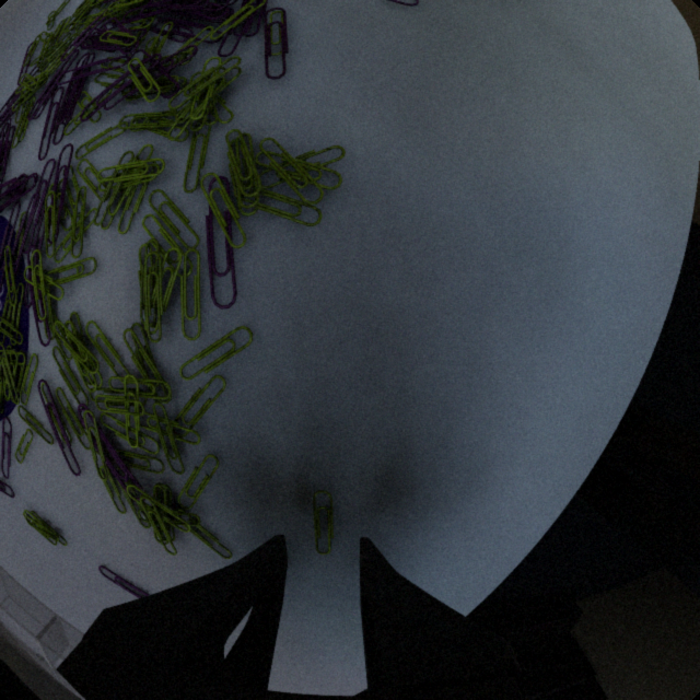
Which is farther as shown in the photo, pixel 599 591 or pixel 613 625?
pixel 599 591

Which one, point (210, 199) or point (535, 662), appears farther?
point (535, 662)

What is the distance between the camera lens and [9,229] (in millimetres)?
105

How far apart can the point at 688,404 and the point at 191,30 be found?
1773mm

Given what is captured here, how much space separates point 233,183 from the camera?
104 millimetres

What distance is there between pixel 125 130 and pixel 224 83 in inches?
1.96

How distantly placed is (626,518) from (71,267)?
569 millimetres

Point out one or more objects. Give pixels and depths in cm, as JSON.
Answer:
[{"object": "purple clip", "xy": [268, 45], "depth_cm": 9.5}, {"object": "green clip", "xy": [329, 544], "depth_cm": 12.0}]

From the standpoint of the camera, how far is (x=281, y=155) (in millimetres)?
100

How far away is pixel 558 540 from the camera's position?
0.967m

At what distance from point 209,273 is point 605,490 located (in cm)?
50.7

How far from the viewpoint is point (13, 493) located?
0.121 m

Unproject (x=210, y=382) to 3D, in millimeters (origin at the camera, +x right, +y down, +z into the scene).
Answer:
(-49, 11, 112)

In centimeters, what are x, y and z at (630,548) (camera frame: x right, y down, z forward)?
(131.6, 93.1, 99.3)

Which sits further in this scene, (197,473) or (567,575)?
(567,575)

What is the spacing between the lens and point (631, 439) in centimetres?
29.0

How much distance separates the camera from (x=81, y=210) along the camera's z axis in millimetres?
102

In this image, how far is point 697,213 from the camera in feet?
2.455
